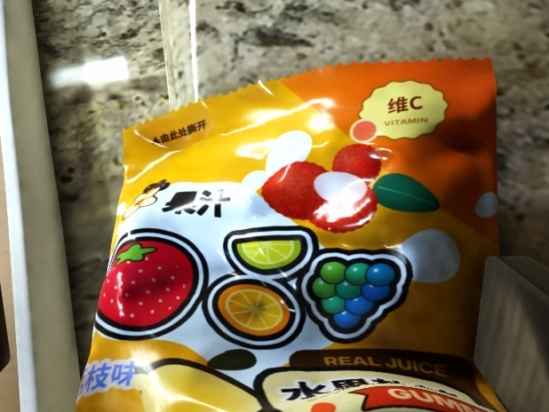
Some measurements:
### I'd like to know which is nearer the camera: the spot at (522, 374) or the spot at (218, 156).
spot at (522, 374)

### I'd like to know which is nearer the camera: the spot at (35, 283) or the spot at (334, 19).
spot at (334, 19)

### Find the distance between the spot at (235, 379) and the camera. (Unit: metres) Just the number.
0.087

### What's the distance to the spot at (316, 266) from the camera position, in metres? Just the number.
0.103

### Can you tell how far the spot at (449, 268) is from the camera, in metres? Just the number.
0.104

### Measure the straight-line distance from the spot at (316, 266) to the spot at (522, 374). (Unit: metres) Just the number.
0.040

